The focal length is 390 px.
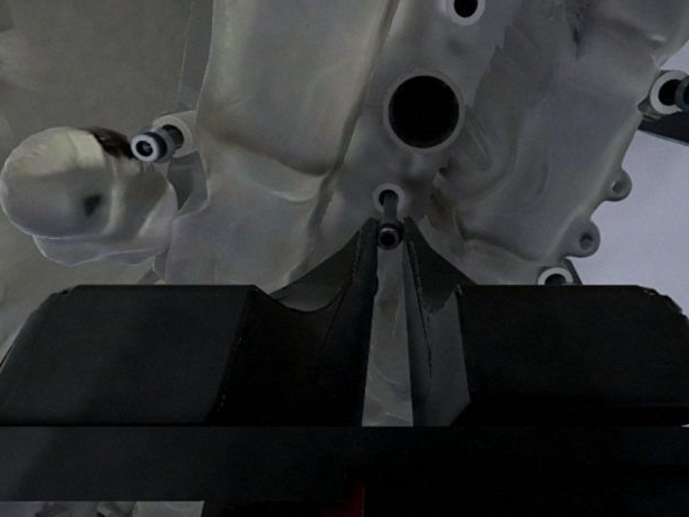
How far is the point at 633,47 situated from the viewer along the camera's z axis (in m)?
0.103

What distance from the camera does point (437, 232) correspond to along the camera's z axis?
158mm

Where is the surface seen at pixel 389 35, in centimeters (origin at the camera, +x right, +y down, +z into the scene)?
(1.7, -8.4, 13.9)

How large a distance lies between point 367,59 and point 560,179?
8.1 cm

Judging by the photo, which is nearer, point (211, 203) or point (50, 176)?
point (50, 176)

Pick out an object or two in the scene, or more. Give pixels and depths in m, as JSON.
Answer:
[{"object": "dark grey bolt", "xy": [389, 221], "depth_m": 0.138}]

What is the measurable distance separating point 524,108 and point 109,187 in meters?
0.136

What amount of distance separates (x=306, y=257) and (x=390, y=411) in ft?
0.270

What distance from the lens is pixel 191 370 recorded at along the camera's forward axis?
0.113 feet

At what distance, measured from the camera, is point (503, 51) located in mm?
132

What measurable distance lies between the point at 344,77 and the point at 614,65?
0.088 meters

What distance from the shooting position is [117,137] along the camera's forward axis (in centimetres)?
14.2

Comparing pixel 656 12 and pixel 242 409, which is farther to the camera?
pixel 656 12

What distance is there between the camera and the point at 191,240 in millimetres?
166

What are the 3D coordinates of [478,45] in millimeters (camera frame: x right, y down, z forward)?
(51, -81, 134)

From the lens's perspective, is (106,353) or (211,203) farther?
(211,203)

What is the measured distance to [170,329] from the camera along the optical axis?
0.120 ft

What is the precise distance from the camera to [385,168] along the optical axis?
16.2cm
